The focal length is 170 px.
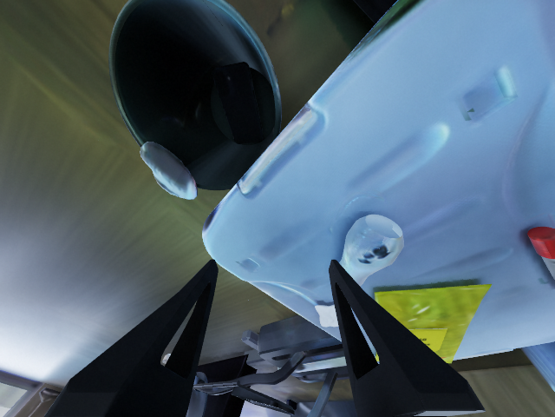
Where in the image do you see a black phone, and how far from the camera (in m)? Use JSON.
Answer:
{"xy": [225, 76], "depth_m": 0.381}

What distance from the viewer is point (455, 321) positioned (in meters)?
0.262

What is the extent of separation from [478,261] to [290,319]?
0.971 meters

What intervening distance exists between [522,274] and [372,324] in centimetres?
32.9

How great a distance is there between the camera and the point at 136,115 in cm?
27.1

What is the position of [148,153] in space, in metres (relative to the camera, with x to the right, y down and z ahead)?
(-0.207, -0.089, 0.271)

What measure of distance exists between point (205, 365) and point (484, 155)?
206.2 cm

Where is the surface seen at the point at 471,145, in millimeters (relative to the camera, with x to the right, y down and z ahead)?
(180, -58, 156)

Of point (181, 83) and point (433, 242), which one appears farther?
point (181, 83)

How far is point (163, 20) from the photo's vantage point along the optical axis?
222 millimetres

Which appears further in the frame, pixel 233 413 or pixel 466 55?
pixel 233 413

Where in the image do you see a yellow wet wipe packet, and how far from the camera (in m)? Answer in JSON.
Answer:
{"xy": [414, 310], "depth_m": 0.263}

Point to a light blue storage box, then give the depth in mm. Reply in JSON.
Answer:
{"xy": [277, 143], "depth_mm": 175}

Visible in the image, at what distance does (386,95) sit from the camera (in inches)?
5.68

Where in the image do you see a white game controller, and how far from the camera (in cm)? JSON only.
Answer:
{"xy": [375, 235], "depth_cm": 16.6}

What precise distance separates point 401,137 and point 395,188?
0.054 metres

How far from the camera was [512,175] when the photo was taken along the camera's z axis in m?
0.168

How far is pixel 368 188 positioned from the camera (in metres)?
0.187

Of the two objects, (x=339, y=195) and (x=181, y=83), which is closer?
(x=339, y=195)

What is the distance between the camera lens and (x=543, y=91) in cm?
13.2

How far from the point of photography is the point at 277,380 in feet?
2.974
